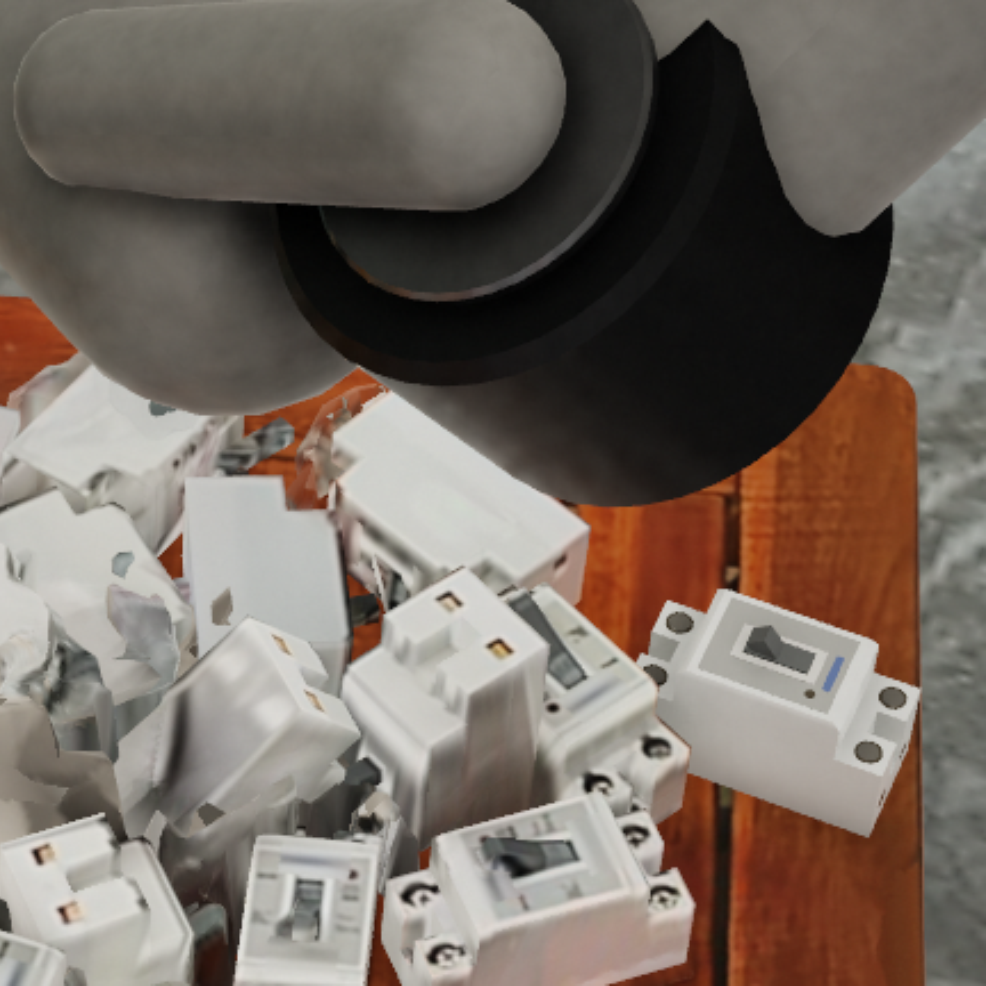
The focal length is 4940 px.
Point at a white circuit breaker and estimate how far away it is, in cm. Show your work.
Position in the image: (485, 930)
Opposite edges: (385, 947), (676, 867)
Apparent size = sqrt((676 - 385)**2 + (947 - 867)**2) = 302 px
Real size ~ 7.7 cm
Depth = focal length * real size / apparent size = 4940 * 7.7 / 302 = 126.0 cm
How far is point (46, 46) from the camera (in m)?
0.84
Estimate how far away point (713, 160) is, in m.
0.78
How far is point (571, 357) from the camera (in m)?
0.79
